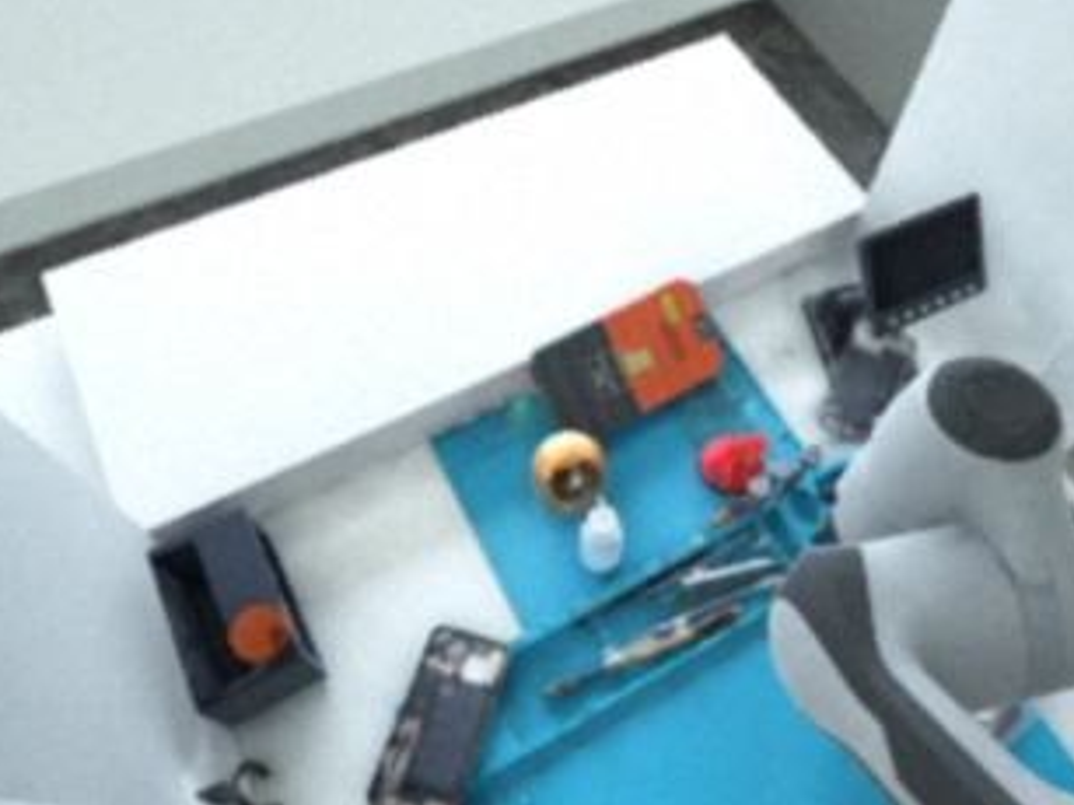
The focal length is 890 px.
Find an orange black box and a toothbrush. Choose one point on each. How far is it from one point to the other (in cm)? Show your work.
Orange black box: at (568, 372), depth ≈ 85.5 cm
Toothbrush: at (715, 624), depth ≈ 78.8 cm
Difference in the image plane ≈ 26.0 cm
Depth difference = 85.5 − 78.8 = 6.7 cm
Straight-line distance = √(difference in the image plane² + depth difference²) = √(26.0² + 6.7²) = 26.8 cm
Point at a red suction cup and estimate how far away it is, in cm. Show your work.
Location: (725, 460)
Edge pixels: (700, 470), (766, 462)
Size in pixels = √((766 − 700)² + (470 − 462)²) = 66 px
True size ≈ 6.3 cm
Depth = focal length × true size ÷ size in pixels = 890 × 6.3 ÷ 66 = 85.0 cm
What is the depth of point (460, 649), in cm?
75.6
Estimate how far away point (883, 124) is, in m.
2.261
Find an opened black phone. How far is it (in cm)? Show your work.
Location: (439, 761)
Edge pixels: (398, 712), (482, 741)
Size in pixels = √((482 − 398)² + (741 − 712)²) = 89 px
True size ≈ 7.3 cm
Depth = focal length × true size ÷ size in pixels = 890 × 7.3 ÷ 89 = 73.0 cm
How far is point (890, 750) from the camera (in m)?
0.389
